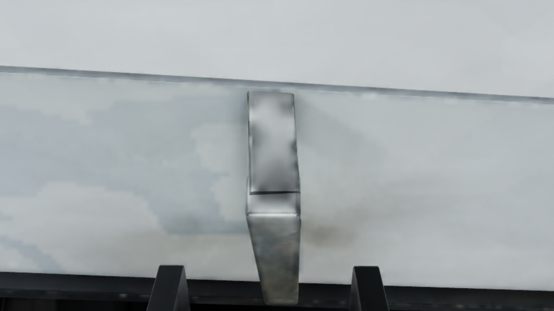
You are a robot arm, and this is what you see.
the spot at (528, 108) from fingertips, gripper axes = right: 66 millimeters; up: 53 millimeters; forward: 6 millimeters
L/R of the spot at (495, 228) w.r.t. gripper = right
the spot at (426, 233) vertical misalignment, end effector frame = down: 18 millimeters
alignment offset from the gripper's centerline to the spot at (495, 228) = right: 87 millimeters; down: 13 millimeters
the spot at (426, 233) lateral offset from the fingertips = right: 62 millimeters
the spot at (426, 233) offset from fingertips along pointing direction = 55 millimeters
